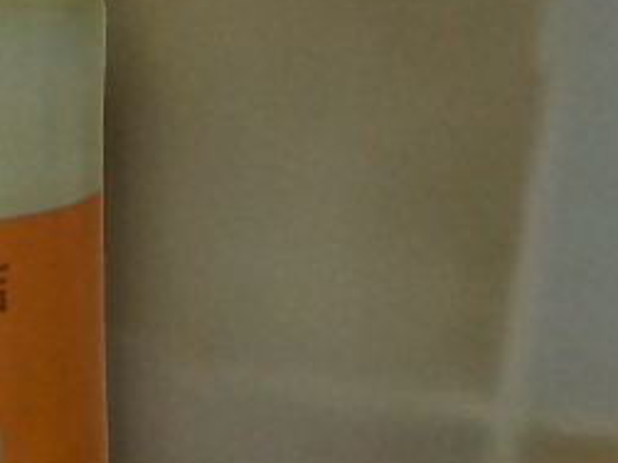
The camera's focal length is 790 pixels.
[INFO] the surface at column 52, row 57 distance from the surface at column 525, row 141: 108 mm
[INFO] nearer of the surface at column 338, row 126 and the surface at column 52, row 57: the surface at column 52, row 57
[INFO] sensor-to-surface at column 513, row 119 distance: 189 mm
[INFO] camera depth of the surface at column 525, row 141: 190 mm
[INFO] estimated depth of the surface at column 67, row 405: 171 mm
[INFO] lens-to-surface at column 92, row 363 distance: 178 mm
